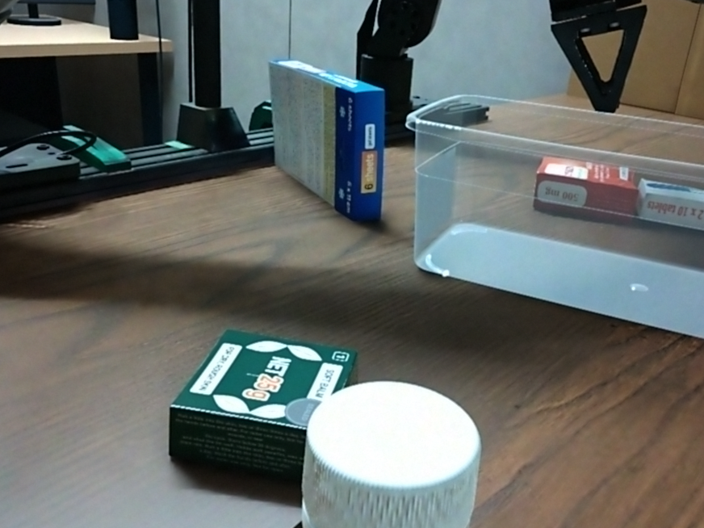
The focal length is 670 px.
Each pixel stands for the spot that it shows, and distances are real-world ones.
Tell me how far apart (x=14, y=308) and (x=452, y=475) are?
33.7 cm

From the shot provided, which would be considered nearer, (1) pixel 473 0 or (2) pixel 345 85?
(2) pixel 345 85

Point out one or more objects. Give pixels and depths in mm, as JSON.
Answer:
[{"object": "blue box", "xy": [331, 165], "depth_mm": 549}, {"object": "clear plastic container", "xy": [648, 222], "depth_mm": 367}]

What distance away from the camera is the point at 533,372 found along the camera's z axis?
341 mm

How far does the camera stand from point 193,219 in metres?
0.515

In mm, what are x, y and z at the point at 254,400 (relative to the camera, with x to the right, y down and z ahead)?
(-38, 53, 263)

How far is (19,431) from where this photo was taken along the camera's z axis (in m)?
0.278

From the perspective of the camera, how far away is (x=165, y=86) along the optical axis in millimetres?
2134

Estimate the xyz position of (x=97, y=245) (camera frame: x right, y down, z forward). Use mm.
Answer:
(-173, -13, 459)

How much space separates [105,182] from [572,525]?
44.3 cm

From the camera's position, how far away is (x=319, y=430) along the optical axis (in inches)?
4.31

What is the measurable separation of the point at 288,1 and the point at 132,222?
133.3 centimetres

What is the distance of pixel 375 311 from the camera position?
39.3 cm

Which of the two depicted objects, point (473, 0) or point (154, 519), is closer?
point (154, 519)

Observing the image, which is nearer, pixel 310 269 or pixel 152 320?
pixel 152 320

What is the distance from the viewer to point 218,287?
41.0 centimetres

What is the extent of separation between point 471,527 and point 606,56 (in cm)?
110.5

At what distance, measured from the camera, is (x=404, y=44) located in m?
0.748
